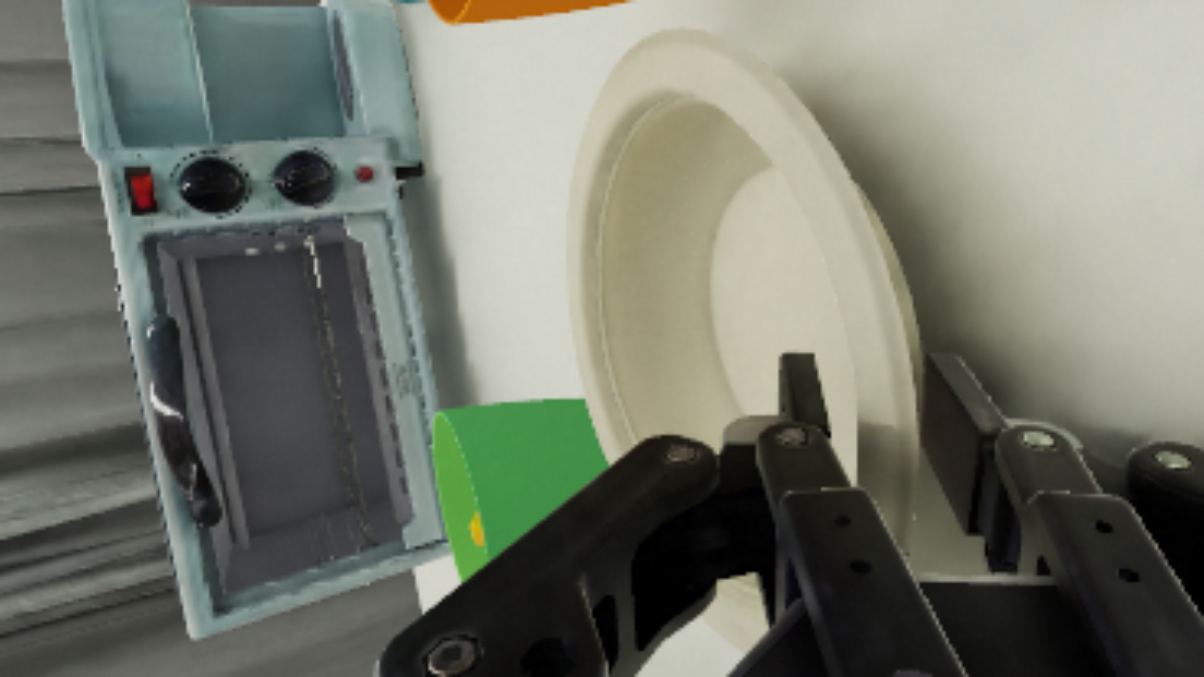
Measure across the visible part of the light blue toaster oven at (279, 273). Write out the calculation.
True size: about 46.7 cm
Opposite edges: (226, 6), (343, 591)
Size in pixels = sqrt((343 - 226)^2 + (591 - 6)^2) = 597 px
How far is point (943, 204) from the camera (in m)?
0.17
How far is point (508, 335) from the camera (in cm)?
48.5
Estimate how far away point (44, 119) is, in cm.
127.5
